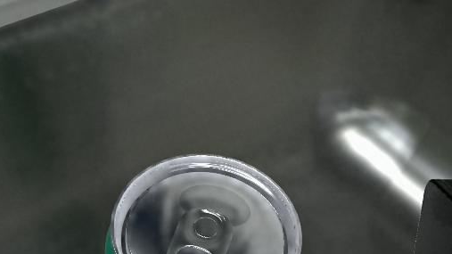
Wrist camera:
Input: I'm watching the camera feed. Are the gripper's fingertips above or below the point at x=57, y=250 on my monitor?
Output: The gripper's fingertips appear above the point at x=57, y=250 in the photo.
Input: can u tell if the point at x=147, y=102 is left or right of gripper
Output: Hmm, left.
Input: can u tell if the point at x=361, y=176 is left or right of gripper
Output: Hmm, right.
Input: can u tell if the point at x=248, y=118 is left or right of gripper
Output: Hmm, right.
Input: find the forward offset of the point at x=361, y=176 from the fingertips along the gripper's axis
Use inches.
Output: The point at x=361, y=176 is 6.7 inches ahead.
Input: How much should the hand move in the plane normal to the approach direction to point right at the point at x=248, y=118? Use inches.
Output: The in-plane displacement from the gripper axis to the point at x=248, y=118 amounts to 1.2 inches right and 1.3 inches down.
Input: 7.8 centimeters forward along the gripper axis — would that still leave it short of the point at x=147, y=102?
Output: Yes.
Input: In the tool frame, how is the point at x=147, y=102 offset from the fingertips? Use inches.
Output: It's 0.6 inches left, 0.5 inches down and 4.9 inches forward.
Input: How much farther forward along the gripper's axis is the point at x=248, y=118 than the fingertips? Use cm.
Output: About 16.2 centimeters.
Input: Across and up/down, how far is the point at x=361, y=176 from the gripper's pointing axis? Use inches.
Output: To line the gripper up with the point at x=361, y=176 in its own frame, it should move 3.6 inches right and 2.6 inches down.
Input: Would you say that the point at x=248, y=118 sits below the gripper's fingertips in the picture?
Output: No.
